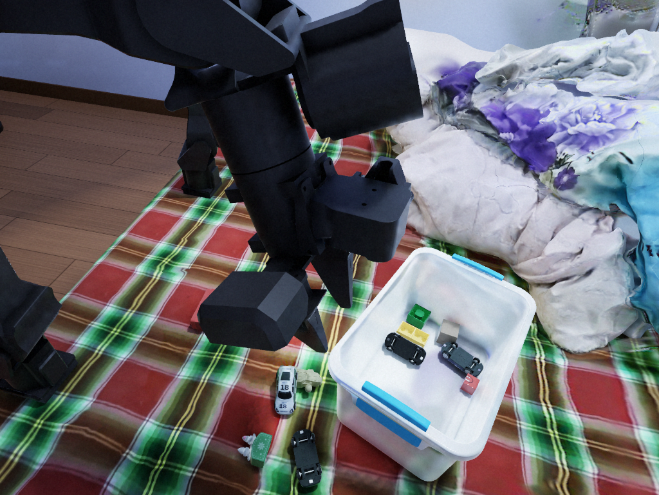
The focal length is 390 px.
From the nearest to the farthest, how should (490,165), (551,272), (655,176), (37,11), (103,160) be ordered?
(37,11) → (655,176) → (551,272) → (490,165) → (103,160)

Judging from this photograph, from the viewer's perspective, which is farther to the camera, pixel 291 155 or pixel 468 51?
pixel 468 51

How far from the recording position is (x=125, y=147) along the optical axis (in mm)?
1893

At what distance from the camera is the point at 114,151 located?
1.859 metres

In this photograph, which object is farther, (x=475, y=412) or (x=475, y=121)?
(x=475, y=121)

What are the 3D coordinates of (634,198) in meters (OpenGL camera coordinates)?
(0.422, 0.068, -0.543)

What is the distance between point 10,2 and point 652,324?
0.769 meters

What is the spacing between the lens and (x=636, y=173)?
1.737 feet

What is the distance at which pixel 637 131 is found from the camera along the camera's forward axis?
55.3cm

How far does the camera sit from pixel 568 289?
23.53 inches

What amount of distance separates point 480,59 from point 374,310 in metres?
0.878

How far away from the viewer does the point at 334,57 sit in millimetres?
208

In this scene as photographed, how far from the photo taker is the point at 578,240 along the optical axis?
584mm

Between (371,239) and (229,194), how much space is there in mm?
102

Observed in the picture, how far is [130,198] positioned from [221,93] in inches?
61.63

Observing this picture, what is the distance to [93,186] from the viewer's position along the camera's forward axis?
163.7cm

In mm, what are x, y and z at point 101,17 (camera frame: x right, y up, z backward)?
(-114, 115, -197)
